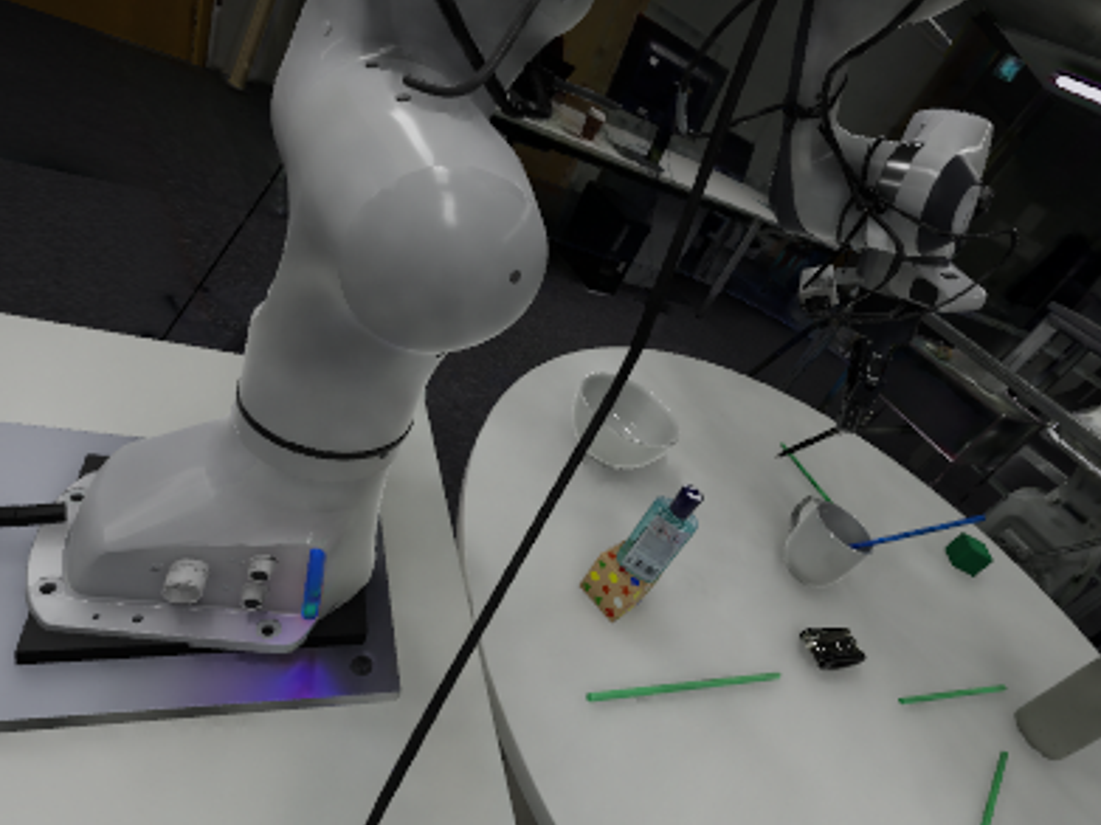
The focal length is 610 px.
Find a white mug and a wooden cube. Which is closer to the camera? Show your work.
White mug: at (820, 553), depth ≈ 79.6 cm
Wooden cube: at (612, 589), depth ≈ 62.0 cm
Comparison: 62.0 < 79.6
Closer to the camera: wooden cube
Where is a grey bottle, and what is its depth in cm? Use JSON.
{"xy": [1065, 727], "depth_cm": 76.5}
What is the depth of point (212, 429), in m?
0.42
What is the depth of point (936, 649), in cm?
87.3
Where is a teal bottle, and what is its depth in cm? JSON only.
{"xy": [651, 558], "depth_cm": 59.9}
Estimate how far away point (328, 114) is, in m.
0.27
